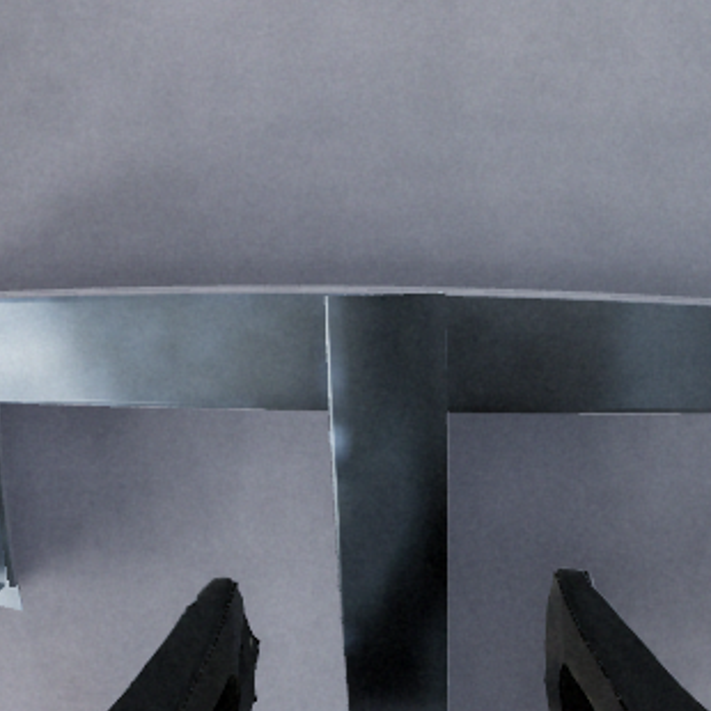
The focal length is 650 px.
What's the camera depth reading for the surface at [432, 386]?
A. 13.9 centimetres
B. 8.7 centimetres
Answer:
B. 8.7 centimetres
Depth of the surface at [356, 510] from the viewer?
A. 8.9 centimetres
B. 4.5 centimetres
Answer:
A. 8.9 centimetres
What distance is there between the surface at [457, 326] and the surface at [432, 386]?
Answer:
0.9 centimetres.
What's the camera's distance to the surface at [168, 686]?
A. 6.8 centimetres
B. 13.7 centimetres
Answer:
A. 6.8 centimetres
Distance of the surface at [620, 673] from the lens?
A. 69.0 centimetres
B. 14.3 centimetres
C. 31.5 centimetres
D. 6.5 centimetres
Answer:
D. 6.5 centimetres
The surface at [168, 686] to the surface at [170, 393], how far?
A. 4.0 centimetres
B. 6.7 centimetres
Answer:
A. 4.0 centimetres
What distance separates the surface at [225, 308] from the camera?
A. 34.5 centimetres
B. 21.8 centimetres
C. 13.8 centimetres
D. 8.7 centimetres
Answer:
D. 8.7 centimetres
